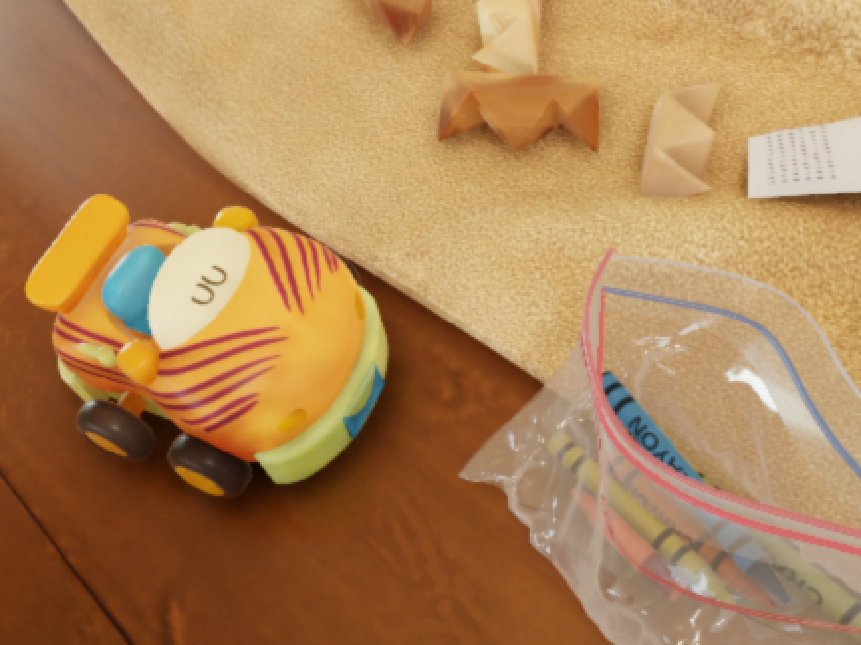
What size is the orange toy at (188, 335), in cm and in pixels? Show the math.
Real size ≈ 12.7 cm
Edges: (35, 264), (366, 419)
Size in pixels = sqrt((366 - 35)^2 + (419 - 264)^2) = 365 px
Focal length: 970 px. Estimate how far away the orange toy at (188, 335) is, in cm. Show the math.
Distance from the camera = focal length * real size / size in pixels = 970 * 12.7 / 365 = 33.8 cm
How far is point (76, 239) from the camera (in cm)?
34.6
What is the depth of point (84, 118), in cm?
49.6
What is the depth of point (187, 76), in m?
0.48
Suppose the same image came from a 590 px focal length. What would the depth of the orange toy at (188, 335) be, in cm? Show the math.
Distance from the camera = focal length * real size / size in pixels = 590 * 12.7 / 365 = 20.5 cm
